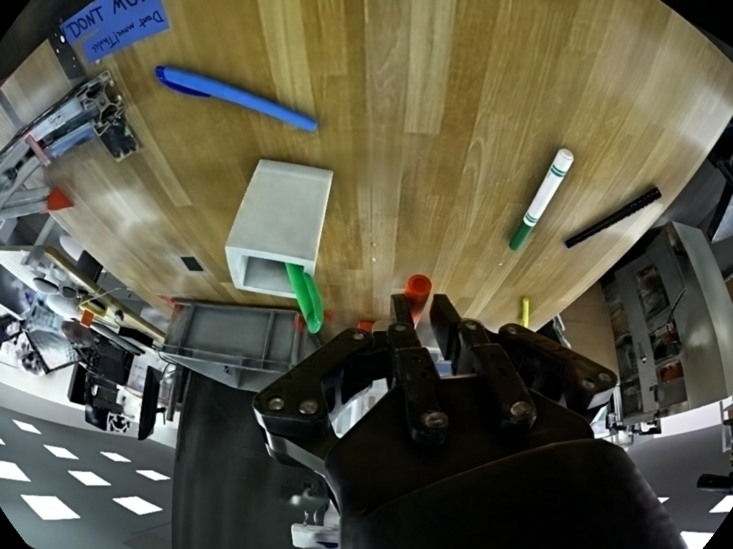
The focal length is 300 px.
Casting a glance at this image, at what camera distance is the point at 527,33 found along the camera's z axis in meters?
0.127

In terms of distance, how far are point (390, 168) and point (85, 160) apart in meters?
0.345

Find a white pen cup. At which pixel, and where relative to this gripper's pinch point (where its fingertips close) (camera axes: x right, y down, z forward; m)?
(281,229), offset (-0.089, -0.053, 0.036)

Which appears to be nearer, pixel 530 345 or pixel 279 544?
pixel 530 345

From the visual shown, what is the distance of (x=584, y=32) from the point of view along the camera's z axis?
11.3 cm

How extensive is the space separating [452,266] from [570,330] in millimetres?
1717

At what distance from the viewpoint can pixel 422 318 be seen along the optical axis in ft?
1.738

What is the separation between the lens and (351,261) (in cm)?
37.9

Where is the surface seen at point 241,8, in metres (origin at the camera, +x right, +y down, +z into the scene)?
(-0.079, -0.168, 0.124)

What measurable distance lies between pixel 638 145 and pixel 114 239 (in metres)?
0.674

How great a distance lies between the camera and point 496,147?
0.701ft

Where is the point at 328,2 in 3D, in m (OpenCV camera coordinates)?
(-0.023, -0.163, 0.126)

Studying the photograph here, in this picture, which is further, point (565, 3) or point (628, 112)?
point (628, 112)

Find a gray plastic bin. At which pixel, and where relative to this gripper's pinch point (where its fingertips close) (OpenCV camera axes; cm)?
[238, 343], offset (-25.9, 10.4, 32.2)

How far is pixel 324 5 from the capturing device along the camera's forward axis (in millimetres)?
127

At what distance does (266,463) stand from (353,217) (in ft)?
4.772

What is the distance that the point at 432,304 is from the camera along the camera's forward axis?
0.533 feet

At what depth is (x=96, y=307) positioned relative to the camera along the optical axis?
617 mm

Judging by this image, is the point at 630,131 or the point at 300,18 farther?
the point at 630,131
